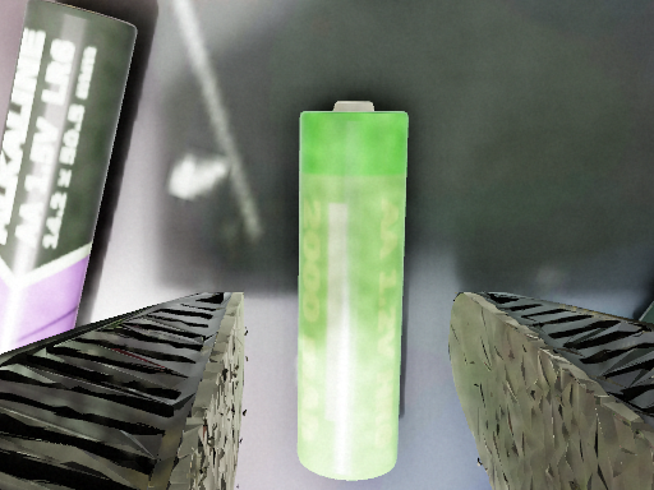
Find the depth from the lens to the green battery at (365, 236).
About 9.6 centimetres
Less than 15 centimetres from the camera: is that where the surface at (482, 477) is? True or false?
True
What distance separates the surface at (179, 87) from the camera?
About 10.5 centimetres
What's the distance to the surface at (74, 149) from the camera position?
About 9.2 centimetres
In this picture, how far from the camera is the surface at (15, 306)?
About 9.4 centimetres
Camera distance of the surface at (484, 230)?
About 11.2 centimetres
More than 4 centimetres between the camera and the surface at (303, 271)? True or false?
True
